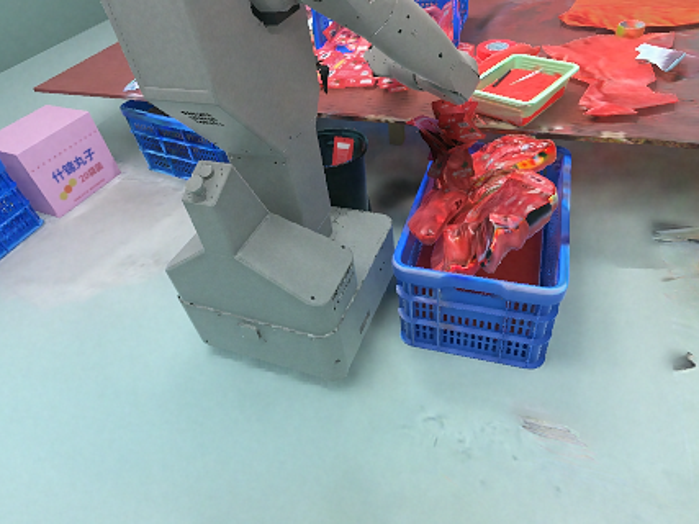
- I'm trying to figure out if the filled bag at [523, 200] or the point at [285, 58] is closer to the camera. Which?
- the point at [285, 58]
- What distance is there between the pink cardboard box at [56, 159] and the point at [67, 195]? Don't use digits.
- seventeen centimetres
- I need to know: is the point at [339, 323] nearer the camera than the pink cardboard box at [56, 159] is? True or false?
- true
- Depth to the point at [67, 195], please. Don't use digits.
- two hundred sixteen centimetres
